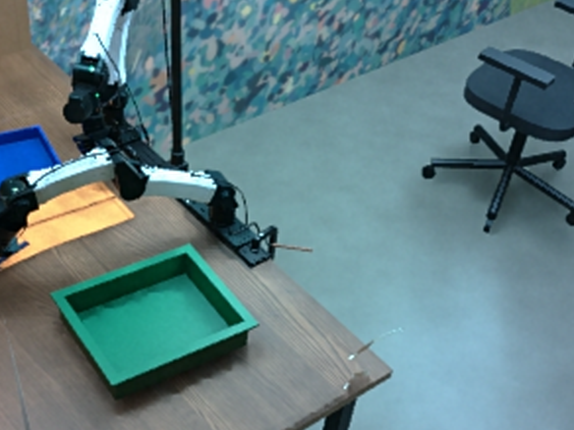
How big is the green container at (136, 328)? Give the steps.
Real size ≈ 36.3 cm
Edges: (80, 348), (225, 286)
Apparent size = sqrt((225 - 80)^2 + (348 - 286)^2) = 158 px
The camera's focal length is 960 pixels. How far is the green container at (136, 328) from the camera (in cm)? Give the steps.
Distance from the camera = focal length * real size / apparent size = 960 * 36.3 / 158 = 220.6 cm
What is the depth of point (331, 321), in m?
2.21
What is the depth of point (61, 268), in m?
2.27
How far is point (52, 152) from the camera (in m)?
2.53
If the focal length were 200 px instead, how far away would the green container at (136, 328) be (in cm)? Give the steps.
Distance from the camera = focal length * real size / apparent size = 200 * 36.3 / 158 = 45.9 cm
